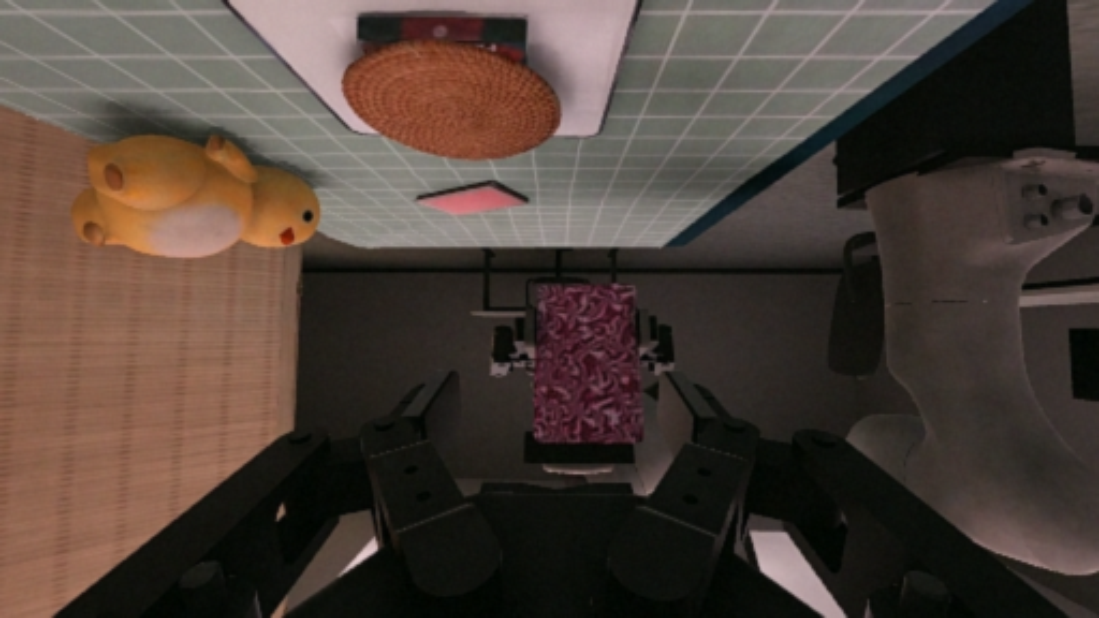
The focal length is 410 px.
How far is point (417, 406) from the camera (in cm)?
11.8
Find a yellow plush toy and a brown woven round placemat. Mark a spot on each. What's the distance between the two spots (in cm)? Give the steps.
Yellow plush toy: at (142, 204), depth ≈ 34.8 cm
Brown woven round placemat: at (391, 80), depth ≈ 25.5 cm
Gap in the image plane ≈ 25.1 cm
Depth gap = 34.8 − 25.5 = 9.3 cm
Straight-line distance = √(gap in the image plane² + depth gap²) = √(25.1² + 9.3²) = 26.8 cm
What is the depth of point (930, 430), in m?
0.434
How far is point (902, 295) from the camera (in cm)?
46.8
